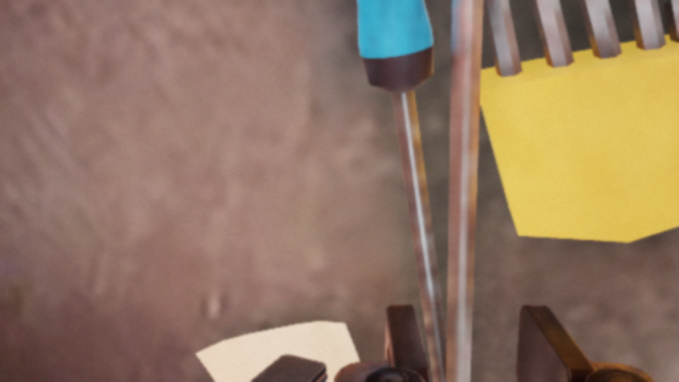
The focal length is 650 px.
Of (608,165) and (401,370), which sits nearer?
(401,370)

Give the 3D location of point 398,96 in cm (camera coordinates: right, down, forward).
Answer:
(1.4, -2.3, 15.6)

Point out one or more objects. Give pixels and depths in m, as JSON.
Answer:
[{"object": "blue handled screwdriver", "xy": [383, 36], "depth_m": 0.146}]

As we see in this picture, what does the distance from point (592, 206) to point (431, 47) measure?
0.177 feet

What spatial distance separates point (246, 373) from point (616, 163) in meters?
0.123

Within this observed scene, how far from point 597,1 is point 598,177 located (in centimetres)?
4.0

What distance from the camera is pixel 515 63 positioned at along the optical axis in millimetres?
152

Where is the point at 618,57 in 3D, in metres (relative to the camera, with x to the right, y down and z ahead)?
(0.063, -0.030, 0.147)

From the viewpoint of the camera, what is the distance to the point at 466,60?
0.141 meters

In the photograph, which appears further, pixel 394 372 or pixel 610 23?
pixel 610 23

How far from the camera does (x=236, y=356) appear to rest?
0.196 meters

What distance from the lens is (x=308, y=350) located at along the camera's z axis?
0.195 meters

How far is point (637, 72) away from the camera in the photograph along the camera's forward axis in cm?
14.3

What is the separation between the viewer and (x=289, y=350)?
0.642 feet

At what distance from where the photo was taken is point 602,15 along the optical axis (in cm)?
14.6

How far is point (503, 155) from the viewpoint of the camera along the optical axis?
154 mm

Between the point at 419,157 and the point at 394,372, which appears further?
the point at 419,157
